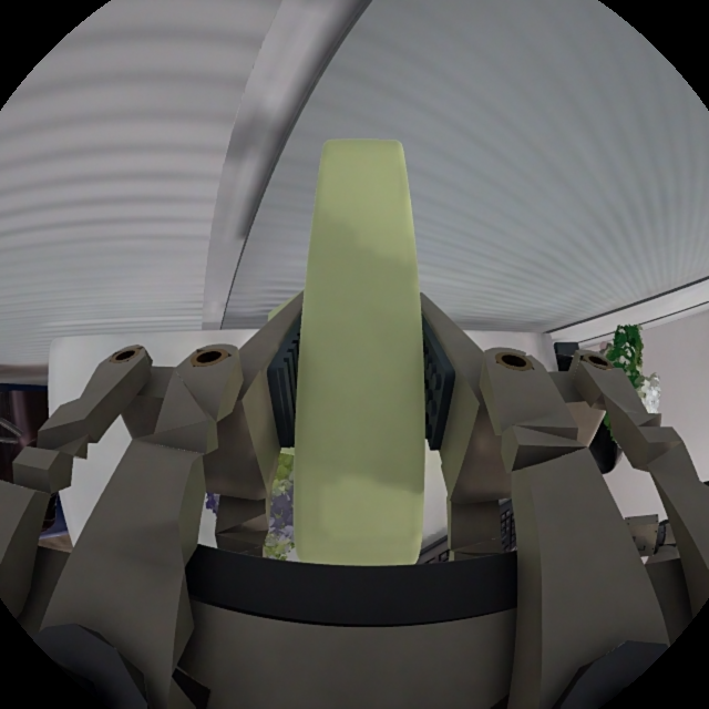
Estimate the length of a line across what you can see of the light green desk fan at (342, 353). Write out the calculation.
Real size ≈ 2.6 cm
Endpoints: (299, 356), (423, 349)
Size in the image = sqrt((423 - 299)^2 + (356 - 349)^2) = 124 px
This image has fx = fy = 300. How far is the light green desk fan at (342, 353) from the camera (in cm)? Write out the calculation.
Depth = focal length * real size / size in the image = 300 * 2.6 / 124 = 6.3 cm
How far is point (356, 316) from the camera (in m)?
0.063
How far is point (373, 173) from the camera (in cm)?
7.5
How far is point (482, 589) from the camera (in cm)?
1.6
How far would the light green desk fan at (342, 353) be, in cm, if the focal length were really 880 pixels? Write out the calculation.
Depth = focal length * real size / size in the image = 880 * 2.6 / 124 = 18.5 cm
